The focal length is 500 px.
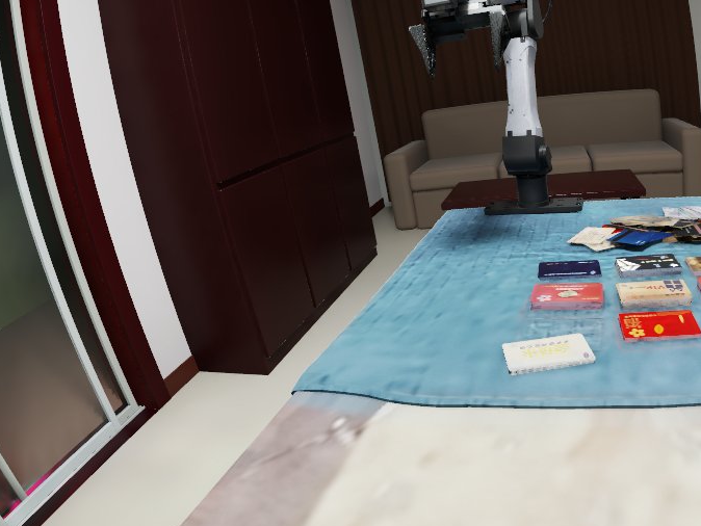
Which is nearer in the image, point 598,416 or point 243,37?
point 598,416

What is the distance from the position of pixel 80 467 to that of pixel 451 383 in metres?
1.85

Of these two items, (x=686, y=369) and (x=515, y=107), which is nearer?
(x=686, y=369)

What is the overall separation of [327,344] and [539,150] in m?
1.62

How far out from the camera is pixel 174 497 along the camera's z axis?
4.850 feet

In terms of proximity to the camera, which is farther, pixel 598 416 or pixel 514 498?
pixel 598 416

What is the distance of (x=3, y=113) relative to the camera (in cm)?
150.7

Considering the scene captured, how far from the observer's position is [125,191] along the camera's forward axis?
1981 millimetres

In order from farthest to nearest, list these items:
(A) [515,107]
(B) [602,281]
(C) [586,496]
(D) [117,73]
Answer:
(D) [117,73] > (A) [515,107] > (B) [602,281] > (C) [586,496]

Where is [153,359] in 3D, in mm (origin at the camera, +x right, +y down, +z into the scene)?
(-857, 406, 2045)

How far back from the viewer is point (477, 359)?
0.50 m

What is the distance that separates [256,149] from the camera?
7.019ft

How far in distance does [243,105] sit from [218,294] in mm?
808

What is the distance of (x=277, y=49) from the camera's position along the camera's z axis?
2.31 metres

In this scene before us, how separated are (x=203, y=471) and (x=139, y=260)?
0.94 meters

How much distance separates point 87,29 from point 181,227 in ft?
3.10

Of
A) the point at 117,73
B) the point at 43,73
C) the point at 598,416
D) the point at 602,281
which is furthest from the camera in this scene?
the point at 117,73

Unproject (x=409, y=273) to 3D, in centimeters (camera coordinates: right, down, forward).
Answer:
(9.0, 1.7, 76.7)

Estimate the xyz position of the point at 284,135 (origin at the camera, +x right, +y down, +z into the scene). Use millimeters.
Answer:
(-321, -610, 2359)

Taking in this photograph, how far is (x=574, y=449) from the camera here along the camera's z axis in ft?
1.14

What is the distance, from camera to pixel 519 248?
772 millimetres

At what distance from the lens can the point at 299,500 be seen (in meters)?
0.37

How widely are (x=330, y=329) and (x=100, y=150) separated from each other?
1.36 meters
